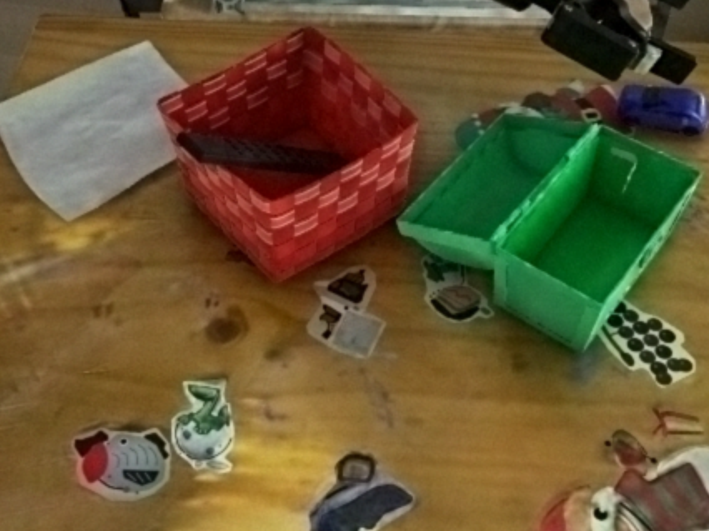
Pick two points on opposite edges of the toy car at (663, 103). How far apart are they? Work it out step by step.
Actual size ≈ 3.4 cm
Edge pixels: (659, 129), (667, 86)
Apparent size = √((667 - 659)² + (129 - 86)²) = 44 px
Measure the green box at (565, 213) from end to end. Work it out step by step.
Actual size ≈ 15.3 cm
Edge pixels: (471, 144), (643, 271)
Apparent size = √((643 - 471)² + (271 - 144)²) = 214 px
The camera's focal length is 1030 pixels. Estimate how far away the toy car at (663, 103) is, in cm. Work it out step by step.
Distance = focal length × actual size / apparent size = 1030 × 3.4 / 44 = 79.6 cm
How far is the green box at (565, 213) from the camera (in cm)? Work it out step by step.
Distance = focal length × actual size / apparent size = 1030 × 15.3 / 214 = 73.6 cm
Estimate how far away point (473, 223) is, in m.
0.719
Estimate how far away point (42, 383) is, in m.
0.642
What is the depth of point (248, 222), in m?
0.660
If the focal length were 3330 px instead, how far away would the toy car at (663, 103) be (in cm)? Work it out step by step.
Distance = focal length × actual size / apparent size = 3330 × 3.4 / 44 = 257.3 cm
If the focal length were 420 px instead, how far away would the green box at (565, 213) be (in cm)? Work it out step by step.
Distance = focal length × actual size / apparent size = 420 × 15.3 / 214 = 30.0 cm
